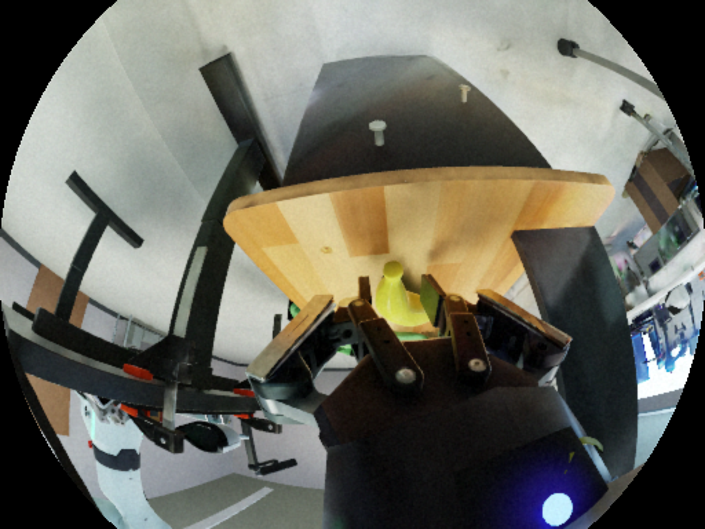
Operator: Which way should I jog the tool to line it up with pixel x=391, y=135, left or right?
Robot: right
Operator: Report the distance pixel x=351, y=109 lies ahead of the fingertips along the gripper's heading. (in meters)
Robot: 0.171 meters
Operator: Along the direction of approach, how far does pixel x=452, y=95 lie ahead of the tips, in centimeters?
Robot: 17.8 centimeters
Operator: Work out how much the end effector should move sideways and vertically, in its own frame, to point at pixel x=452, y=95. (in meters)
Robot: 0.113 meters right, then 0.206 meters up
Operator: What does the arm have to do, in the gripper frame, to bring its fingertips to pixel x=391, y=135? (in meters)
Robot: 0.011 meters right, then 0.121 meters up, then 0.102 meters forward
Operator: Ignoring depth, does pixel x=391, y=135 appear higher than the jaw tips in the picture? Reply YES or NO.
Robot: YES
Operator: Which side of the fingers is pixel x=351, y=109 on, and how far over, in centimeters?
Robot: 3.0 centimeters left
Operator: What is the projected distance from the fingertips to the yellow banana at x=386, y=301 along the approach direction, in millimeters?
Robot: 8 millimeters
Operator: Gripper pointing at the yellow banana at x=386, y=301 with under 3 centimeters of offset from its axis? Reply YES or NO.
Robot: YES
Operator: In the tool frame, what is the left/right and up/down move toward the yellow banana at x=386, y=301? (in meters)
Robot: 0.004 meters left, then 0.017 meters down
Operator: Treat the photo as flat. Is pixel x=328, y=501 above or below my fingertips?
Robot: below
